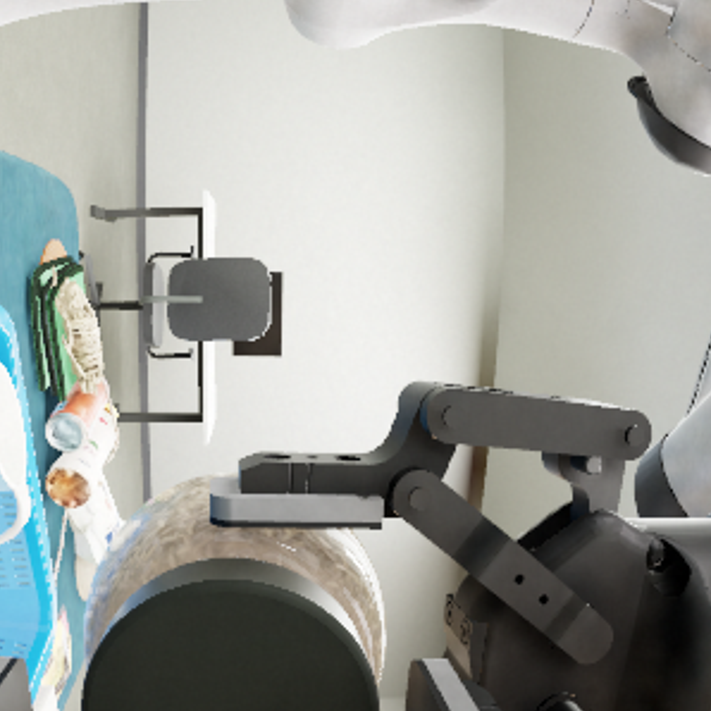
In camera coordinates, the surface at (311,547) has a depth of fifteen centimetres.
The surface at (631,29) sits fifty-two centimetres from the camera.
From where the picture was taken, the surface at (34,249) is about seventy-four centimetres away.
A straight line from the surface at (631,29) to the surface at (1,690) would be sixty-three centimetres long.
